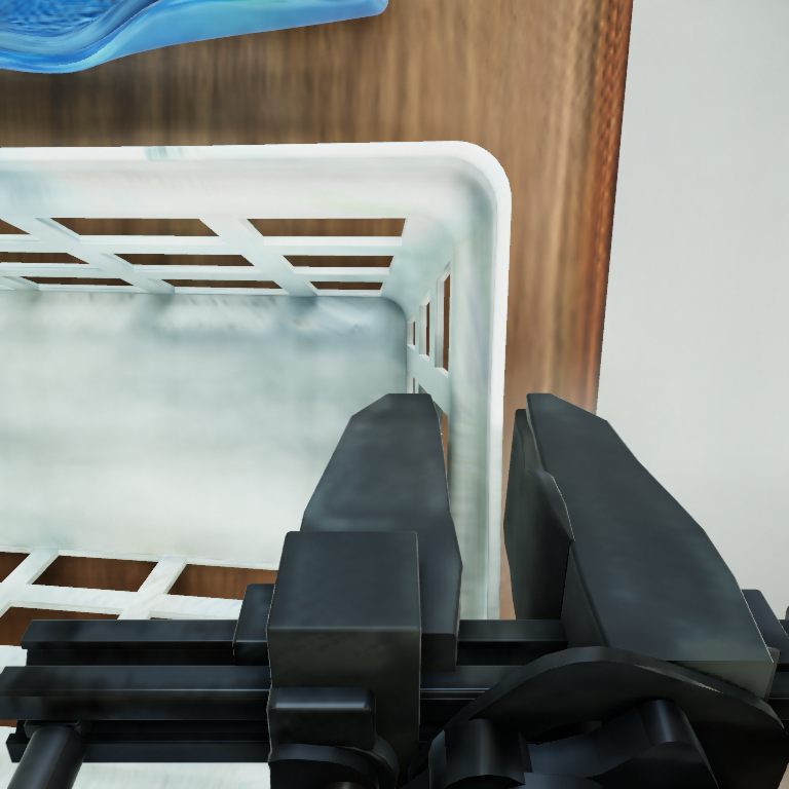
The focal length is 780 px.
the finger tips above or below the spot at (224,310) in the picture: below
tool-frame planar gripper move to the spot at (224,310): left 1.9 in; up 0.1 in
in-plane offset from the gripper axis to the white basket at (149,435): left 2.6 in; down 0.9 in
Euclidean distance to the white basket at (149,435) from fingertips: 3.4 in
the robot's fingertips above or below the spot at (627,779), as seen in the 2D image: above
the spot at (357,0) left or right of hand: left
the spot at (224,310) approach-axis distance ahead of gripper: 2.2 in
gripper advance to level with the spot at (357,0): 1.9 in
